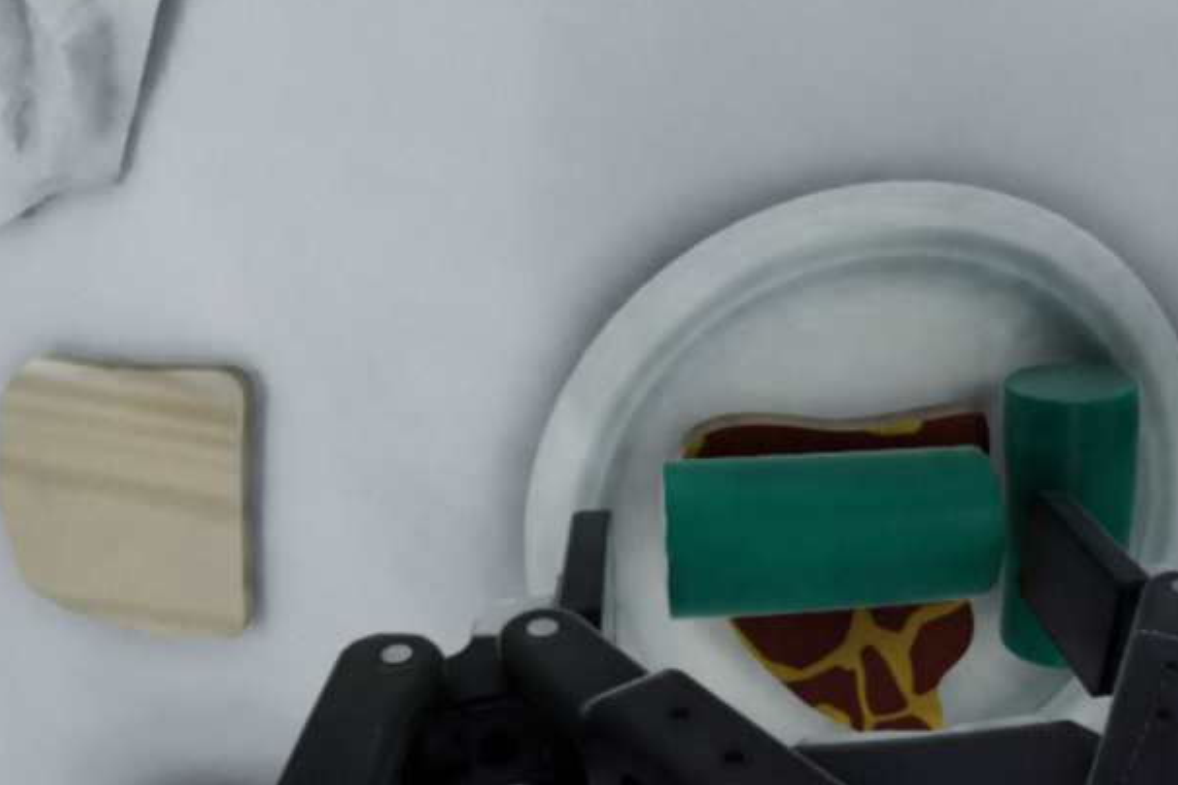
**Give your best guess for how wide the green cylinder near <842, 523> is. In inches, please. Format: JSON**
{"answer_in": 1.1}

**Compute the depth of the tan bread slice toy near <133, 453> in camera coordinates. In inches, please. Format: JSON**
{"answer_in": 7.0}

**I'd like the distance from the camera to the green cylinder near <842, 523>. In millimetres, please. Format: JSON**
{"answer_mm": 153}

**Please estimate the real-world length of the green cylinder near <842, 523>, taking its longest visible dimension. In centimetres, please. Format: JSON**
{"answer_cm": 6.1}

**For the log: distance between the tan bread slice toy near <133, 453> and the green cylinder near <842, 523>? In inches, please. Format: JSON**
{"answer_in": 6.0}

